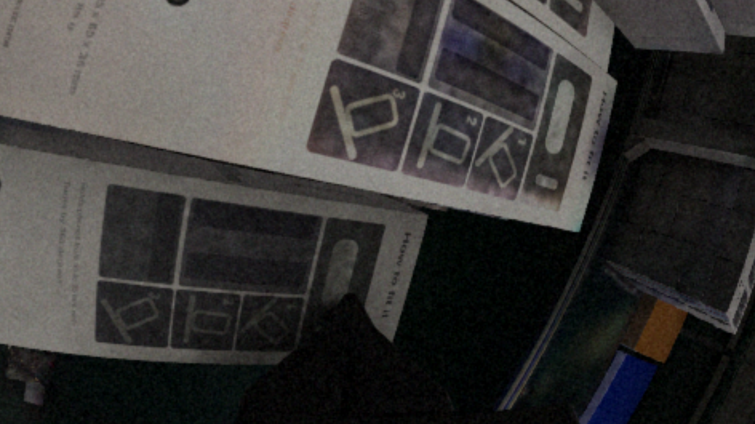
In this picture, how far from the camera is the spot at (85, 375)?
(a) 0.10 m
(b) 0.26 m
(c) 0.43 m
(d) 0.16 m
b
Measure the gap from the fingertips to the spot at (200, 420).
(a) 0.14 m
(b) 0.08 m
(c) 0.04 m
(d) 0.25 m
d
In the image from the wrist camera, what shift lines the gripper up on the spot at (85, 375)?
(a) left 0.20 m / up 0.13 m
(b) right 0.20 m / up 0.13 m
(c) right 0.20 m / down 0.13 m
(d) left 0.20 m / down 0.13 m
d
Camera view: the spot at (536, 285) left or right of the gripper?
(a) right
(b) left
a
What's the remaining forward stroke to the spot at (536, 285)?
(a) 0.28 m
(b) 0.15 m
a
